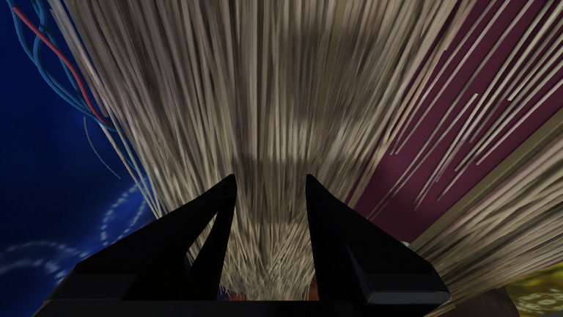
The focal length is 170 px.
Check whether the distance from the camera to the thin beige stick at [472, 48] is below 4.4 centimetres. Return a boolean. false
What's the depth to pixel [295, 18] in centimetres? Pixel [295, 18] sits about 7.1 centimetres away.
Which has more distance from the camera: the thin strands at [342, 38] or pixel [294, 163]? Probably pixel [294, 163].
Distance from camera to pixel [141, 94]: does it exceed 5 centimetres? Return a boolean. true
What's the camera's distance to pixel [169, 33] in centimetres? It's about 7.3 centimetres away.
